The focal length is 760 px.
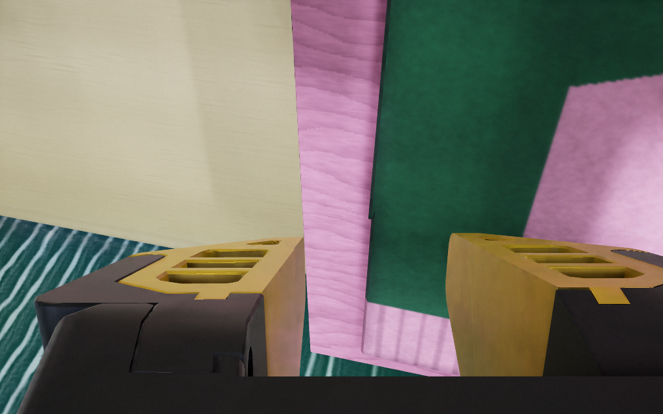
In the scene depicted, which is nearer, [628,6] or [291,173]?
[628,6]

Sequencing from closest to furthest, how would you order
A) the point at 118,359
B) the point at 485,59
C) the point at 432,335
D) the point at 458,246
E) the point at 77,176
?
the point at 118,359
the point at 458,246
the point at 485,59
the point at 432,335
the point at 77,176

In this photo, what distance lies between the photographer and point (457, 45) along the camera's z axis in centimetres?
17.0

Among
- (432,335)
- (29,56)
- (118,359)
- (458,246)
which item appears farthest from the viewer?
(29,56)

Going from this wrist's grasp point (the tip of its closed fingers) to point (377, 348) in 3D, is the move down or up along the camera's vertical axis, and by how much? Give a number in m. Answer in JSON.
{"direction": "down", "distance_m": 0.037}

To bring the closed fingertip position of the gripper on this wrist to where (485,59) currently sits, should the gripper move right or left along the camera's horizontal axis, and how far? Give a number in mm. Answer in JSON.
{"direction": "right", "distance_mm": 25}

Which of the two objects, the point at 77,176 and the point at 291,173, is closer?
the point at 291,173

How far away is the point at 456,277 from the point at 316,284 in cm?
11.6

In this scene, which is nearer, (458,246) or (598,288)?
(598,288)

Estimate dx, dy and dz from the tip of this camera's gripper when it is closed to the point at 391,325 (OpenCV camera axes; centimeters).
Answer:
(1.1, 2.7, 10.2)

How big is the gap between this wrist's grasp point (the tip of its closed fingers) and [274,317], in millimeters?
54

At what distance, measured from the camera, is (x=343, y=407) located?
0.062 meters

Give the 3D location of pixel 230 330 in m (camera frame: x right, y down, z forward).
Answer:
(-0.010, 0.012, 0.072)

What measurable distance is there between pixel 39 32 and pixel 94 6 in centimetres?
3.2

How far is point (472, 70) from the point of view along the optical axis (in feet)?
0.571

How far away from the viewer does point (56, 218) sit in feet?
1.270

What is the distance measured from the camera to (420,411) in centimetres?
6.2

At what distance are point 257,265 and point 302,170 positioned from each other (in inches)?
4.39

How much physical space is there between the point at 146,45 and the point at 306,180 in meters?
0.110

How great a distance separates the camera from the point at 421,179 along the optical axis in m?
0.202

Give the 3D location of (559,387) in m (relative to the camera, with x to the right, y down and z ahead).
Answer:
(0.019, 0.015, 0.065)

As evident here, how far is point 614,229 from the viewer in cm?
19.8

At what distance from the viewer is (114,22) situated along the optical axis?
287 millimetres

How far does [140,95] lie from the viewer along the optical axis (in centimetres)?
31.1

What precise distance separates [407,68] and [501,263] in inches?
3.12

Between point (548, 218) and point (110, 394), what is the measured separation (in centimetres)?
15.7

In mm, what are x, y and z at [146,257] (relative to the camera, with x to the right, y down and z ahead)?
(-29, 8, 117)
